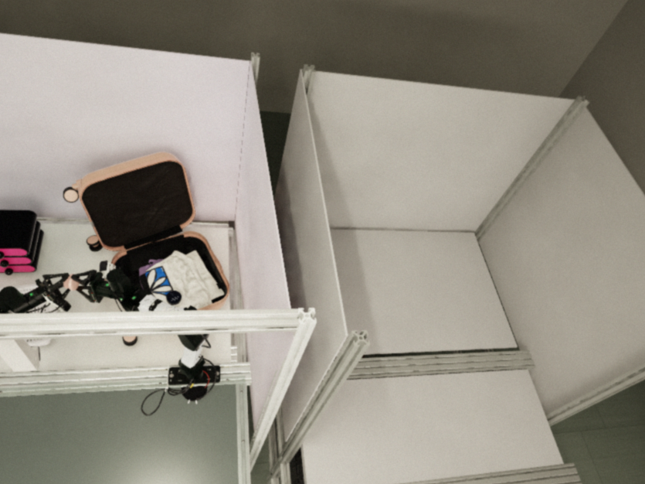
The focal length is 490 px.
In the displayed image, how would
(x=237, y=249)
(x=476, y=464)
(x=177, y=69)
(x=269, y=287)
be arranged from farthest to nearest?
(x=237, y=249) → (x=476, y=464) → (x=177, y=69) → (x=269, y=287)

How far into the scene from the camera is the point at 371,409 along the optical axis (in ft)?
6.716

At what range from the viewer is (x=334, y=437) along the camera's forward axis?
1.947 metres

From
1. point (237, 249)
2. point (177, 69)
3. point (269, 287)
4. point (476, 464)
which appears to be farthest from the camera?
point (237, 249)

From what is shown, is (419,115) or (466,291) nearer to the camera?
(419,115)

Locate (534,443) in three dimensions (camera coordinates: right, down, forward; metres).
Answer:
(0.927, 0.878, 2.109)

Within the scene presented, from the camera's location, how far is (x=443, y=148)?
2.217 m

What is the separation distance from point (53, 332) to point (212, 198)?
4.567 feet

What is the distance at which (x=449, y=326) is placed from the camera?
237.0 cm

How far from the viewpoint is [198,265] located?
218.9 cm

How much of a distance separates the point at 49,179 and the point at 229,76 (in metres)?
0.939

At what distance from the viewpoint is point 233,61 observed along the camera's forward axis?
5.713 feet

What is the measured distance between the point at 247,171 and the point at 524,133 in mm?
1269

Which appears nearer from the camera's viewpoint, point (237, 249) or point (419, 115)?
point (419, 115)

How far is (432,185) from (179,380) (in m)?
1.478

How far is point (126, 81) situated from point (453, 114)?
129.4 centimetres

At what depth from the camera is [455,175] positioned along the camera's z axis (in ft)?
7.834

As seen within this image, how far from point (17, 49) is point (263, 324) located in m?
1.299

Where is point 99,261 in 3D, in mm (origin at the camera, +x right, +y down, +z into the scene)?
(-994, 88, 2182)

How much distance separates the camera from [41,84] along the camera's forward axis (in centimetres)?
172.0

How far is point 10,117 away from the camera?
1.814 meters

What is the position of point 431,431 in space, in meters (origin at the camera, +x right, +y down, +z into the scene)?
(0.460, 0.797, 2.045)

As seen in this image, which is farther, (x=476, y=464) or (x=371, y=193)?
(x=371, y=193)
